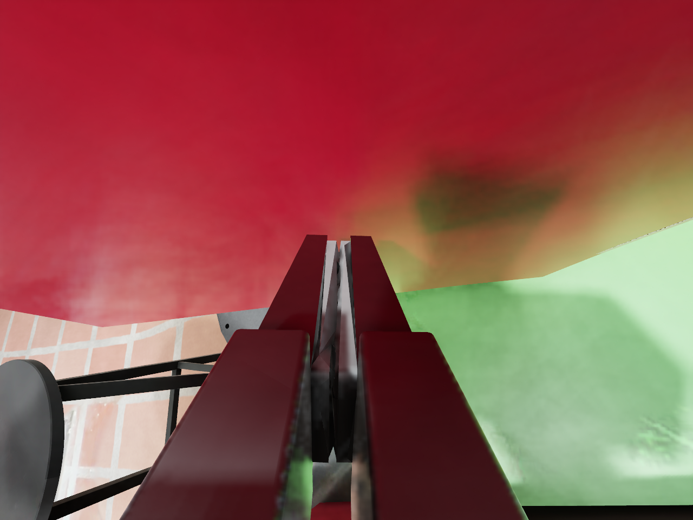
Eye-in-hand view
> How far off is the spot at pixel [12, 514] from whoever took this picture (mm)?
453 millimetres
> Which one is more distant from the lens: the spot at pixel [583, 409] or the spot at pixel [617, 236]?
the spot at pixel [583, 409]
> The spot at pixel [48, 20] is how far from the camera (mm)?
30 millimetres
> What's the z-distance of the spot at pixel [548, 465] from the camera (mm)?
195 millimetres
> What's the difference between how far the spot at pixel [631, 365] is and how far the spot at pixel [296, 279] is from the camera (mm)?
140 millimetres
